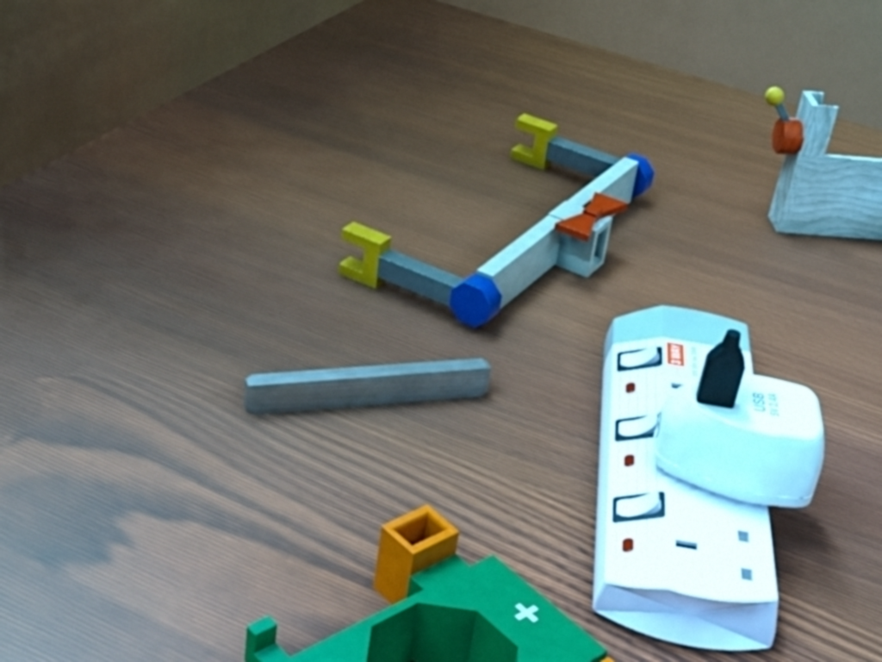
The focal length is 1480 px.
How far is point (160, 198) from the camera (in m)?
0.796
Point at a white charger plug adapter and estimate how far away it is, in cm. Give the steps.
Location: (773, 458)
Edges: (682, 385), (813, 493)
Apparent size = √((813 - 682)² + (493 - 385)²) = 170 px
Physical size ≈ 6.6 cm
Depth = focal length × physical size / apparent size = 1480 × 6.6 / 170 = 57.5 cm
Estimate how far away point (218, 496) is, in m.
0.595
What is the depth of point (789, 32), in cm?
100.1
